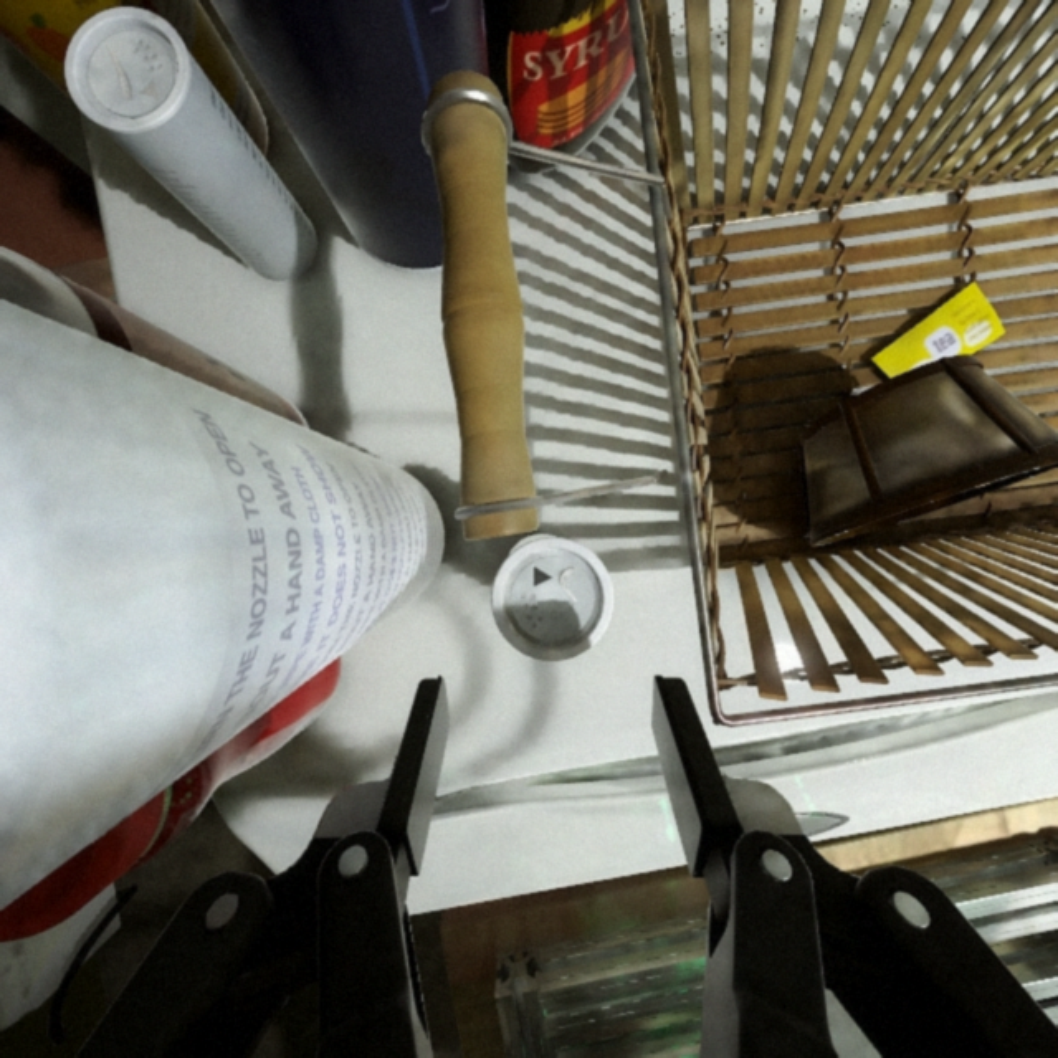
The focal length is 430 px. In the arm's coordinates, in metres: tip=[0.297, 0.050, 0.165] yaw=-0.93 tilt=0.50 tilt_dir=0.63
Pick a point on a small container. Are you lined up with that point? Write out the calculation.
Small container: at (544, 574)
Spot straight below the gripper: (536, 610)
Gap right in the picture ≈ 0.000 m
Gap up in the picture ≈ 0.030 m
Picture right, in the arm's axes = (cos(yaw), sin(yaw)) = (cos(-0.93), sin(-0.93)) = (0.598, -0.802)
Picture up, in the arm's axes = (-sin(yaw), cos(yaw)) = (0.802, 0.598)
Move = gap right * picture right + gap up * picture up = 0.000 * (0.598, -0.802) + 0.030 * (0.802, 0.598) = (0.024, 0.018) m
Goal = tip + move = (0.297, 0.050) + (0.024, 0.018) = (0.321, 0.068) m
Length of the move = sqrt(0.024^2 + 0.018^2) = 0.030 m
Lined up (within 0.02 m)? 0.030 >= 0.02, so no
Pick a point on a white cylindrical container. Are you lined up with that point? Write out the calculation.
White cylindrical container: at (136, 98)
Spot straight below the gripper: (536, 610)
Gap right in the picture ≈ -0.138 m
Gap up in the picture ≈ 0.190 m
Picture right, in the arm's axes = (cos(yaw), sin(yaw)) = (cos(-0.93), sin(-0.93)) = (0.598, -0.802)
Picture up, in the arm's axes = (-sin(yaw), cos(yaw)) = (0.802, 0.598)
Move = gap right * picture right + gap up * picture up = -0.138 * (0.598, -0.802) + 0.190 * (0.802, 0.598) = (0.070, 0.224) m
Goal = tip + move = (0.297, 0.050) + (0.070, 0.224) = (0.367, 0.274) m
Length of the move = sqrt(0.070^2 + 0.224^2) = 0.235 m
Lined up (within 0.02 m)? 0.235 >= 0.02, so no
